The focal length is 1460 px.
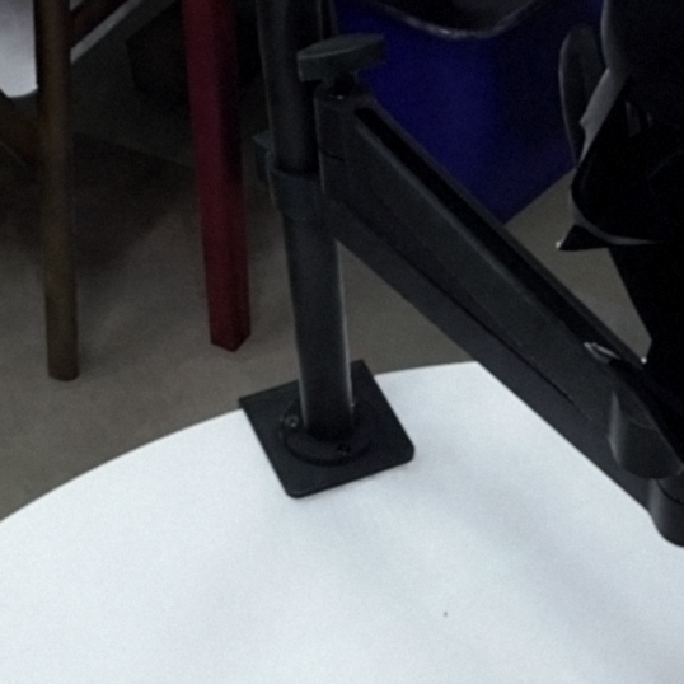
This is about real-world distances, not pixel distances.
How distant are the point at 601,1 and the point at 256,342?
63.3 centimetres

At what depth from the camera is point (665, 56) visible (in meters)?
0.289

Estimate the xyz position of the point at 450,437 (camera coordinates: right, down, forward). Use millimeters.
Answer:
(60, 54, 814)

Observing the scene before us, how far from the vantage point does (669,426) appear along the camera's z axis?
342mm

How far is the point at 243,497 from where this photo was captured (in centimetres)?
79.1

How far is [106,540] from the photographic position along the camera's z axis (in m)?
0.774

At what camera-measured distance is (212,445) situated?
82.1cm

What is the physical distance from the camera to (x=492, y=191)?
1.974 m

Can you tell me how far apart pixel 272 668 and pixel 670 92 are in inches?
18.51

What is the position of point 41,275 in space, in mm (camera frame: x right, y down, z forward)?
(-425, -94, 2041)

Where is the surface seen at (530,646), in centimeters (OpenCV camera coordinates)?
(9.2, 14.9, 70.9)

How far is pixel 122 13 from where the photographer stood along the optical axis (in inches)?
70.76

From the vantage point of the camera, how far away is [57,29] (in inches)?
64.78

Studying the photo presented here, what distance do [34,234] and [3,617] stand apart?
142.8 cm

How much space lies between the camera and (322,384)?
30.44 inches

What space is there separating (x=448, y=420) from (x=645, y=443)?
1.132ft
